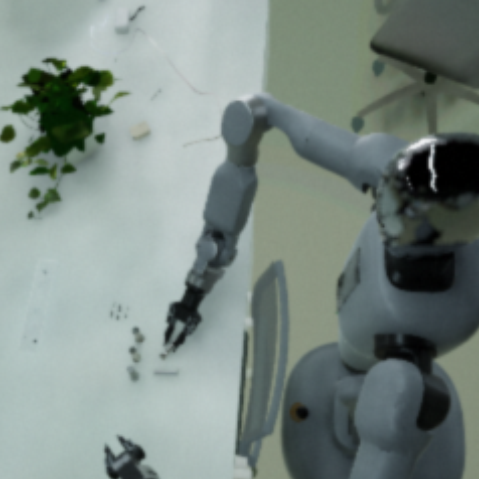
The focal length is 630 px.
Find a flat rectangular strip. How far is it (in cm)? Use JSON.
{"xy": [29, 327], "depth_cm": 181.7}
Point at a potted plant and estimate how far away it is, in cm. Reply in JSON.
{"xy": [71, 123], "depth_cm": 191.8}
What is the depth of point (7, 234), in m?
1.977
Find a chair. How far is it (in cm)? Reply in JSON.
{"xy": [469, 39], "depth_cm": 234.2}
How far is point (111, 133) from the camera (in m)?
2.091
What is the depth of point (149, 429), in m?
1.635
